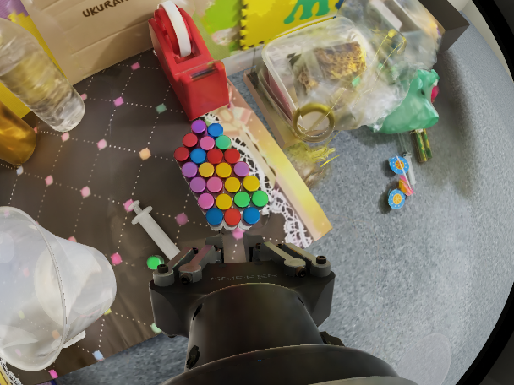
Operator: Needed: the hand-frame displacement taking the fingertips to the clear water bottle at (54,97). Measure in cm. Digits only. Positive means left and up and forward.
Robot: (22.3, 15.3, 5.7)
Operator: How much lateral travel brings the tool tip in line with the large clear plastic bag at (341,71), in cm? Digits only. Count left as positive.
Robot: -18.9
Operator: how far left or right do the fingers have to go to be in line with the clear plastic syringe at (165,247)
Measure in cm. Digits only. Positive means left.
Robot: 7.3
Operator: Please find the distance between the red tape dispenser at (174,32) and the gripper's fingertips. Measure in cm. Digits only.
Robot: 25.1
